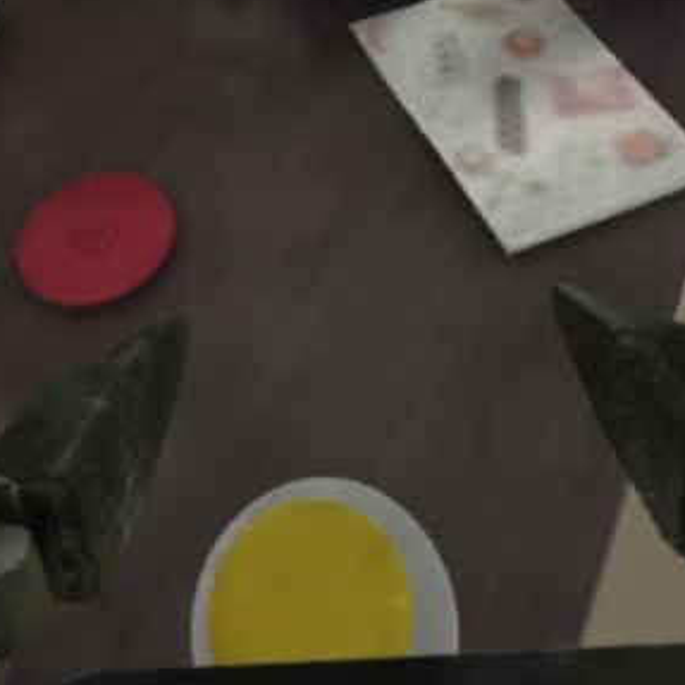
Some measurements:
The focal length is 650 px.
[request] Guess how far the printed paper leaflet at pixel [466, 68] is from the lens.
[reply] 39.8 centimeters
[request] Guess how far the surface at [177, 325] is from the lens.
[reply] 13.0 centimeters
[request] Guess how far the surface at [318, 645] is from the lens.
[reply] 13.1 centimeters
